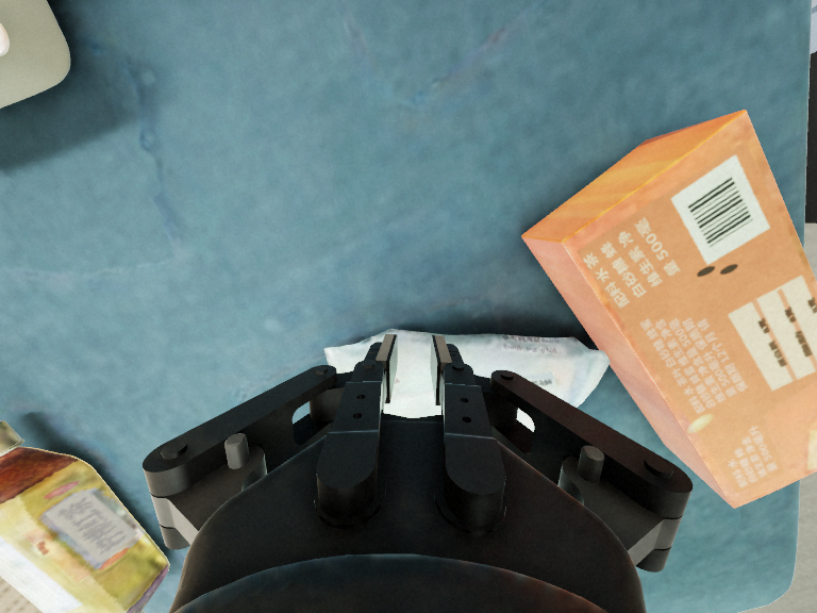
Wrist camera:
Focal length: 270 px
Input: left or right for point (649,67)
Output: Right
Input: Tell me whether point (62,171) is left or right of the end effector.
Output: Left
Input: Need to align with point (412,217): what's my horizontal and vertical correction?
Output: 0.2cm to the left, 7.7cm up
